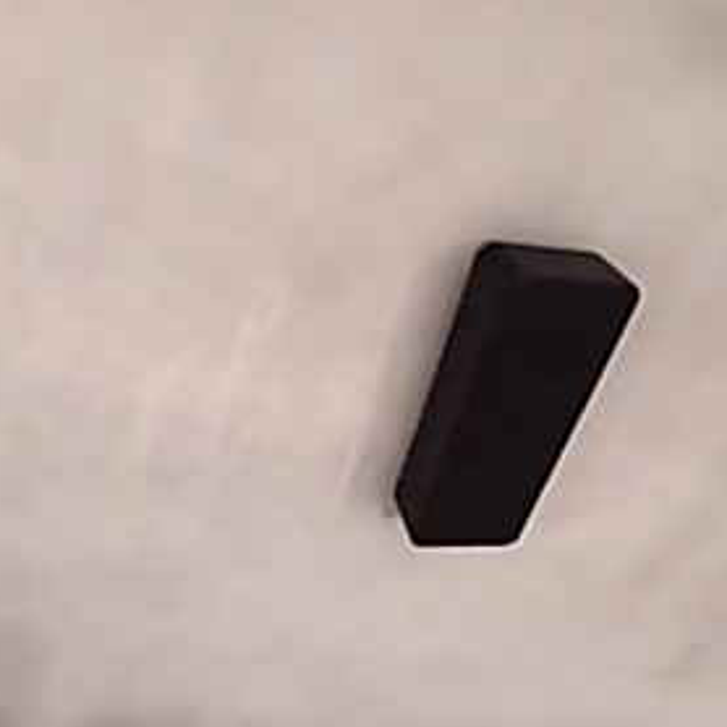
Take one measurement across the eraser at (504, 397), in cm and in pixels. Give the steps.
Real size ≈ 5.6 cm
Endpoints: (431, 372), (577, 422)
Size in the image = sqrt((577 - 431)^2 + (422 - 372)^2) = 154 px
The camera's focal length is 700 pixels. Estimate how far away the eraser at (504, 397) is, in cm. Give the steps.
Depth = focal length * real size / size in the image = 700 * 5.6 / 154 = 25.5 cm
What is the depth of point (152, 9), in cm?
18.1
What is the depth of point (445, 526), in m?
0.28
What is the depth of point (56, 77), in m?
0.19
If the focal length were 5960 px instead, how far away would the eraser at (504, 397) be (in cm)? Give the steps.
Depth = focal length * real size / size in the image = 5960 * 5.6 / 154 = 216.7 cm
